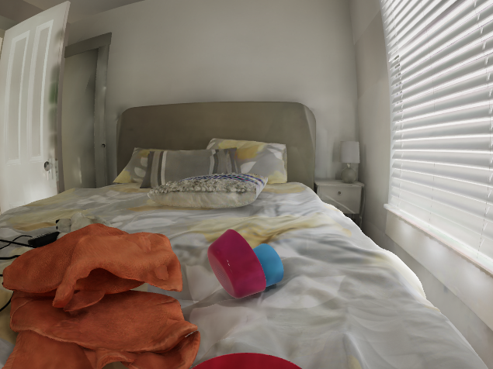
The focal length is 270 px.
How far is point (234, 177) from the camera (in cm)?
117.2
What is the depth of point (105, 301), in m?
0.356
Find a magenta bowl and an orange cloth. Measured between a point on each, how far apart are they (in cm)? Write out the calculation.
Magenta bowl: pixel (230, 258), depth ≈ 39.6 cm
Orange cloth: pixel (101, 324), depth ≈ 29.7 cm
Offset in the image plane ≈ 18.5 cm
Depth offset = 39.6 − 29.7 = 9.9 cm
Total distance = √(offset in the image plane² + depth offset²) = √(18.5² + 9.9²) = 21.0 cm
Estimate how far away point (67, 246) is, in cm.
34.6
